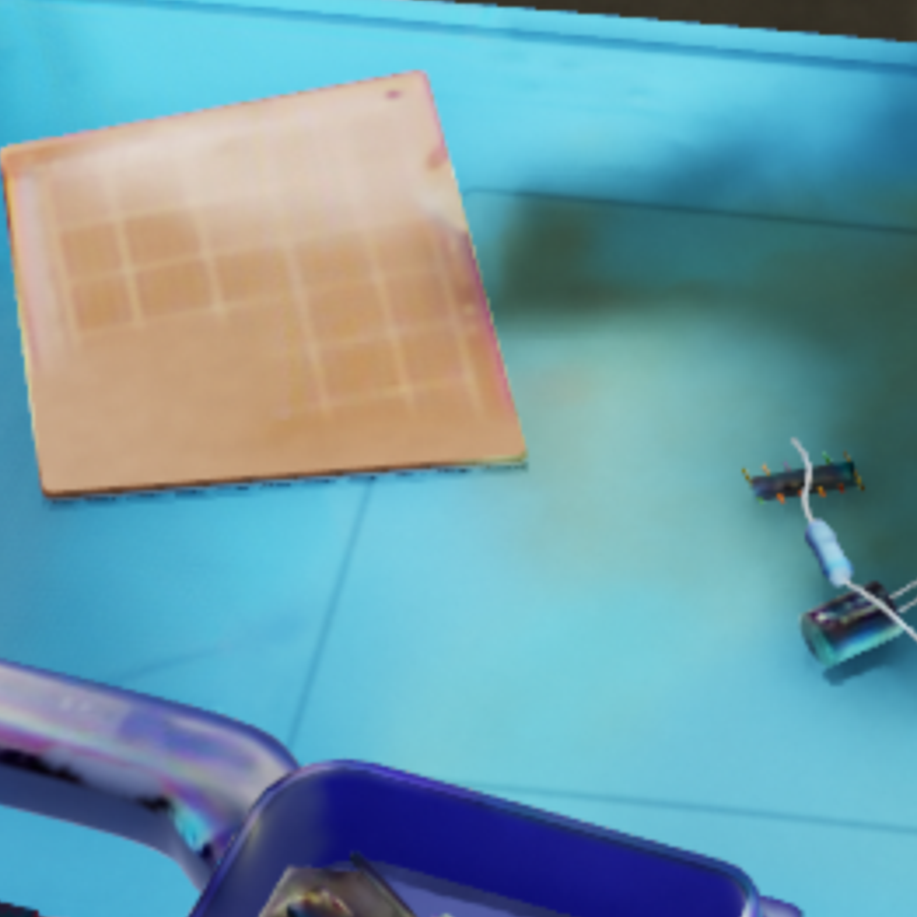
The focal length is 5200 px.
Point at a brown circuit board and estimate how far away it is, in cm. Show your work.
Pixel: (323, 274)
Edges: (21, 323), (479, 265)
Size in pixels = sqrt((479 - 21)**2 + (323 - 265)**2) = 462 px
Real size ~ 7.2 cm
Distance from the camera = focal length * real size / size in pixels = 5200 * 7.2 / 462 = 81.0 cm
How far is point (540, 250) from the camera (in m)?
0.828
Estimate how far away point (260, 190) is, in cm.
83.7
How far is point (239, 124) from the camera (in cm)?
84.9
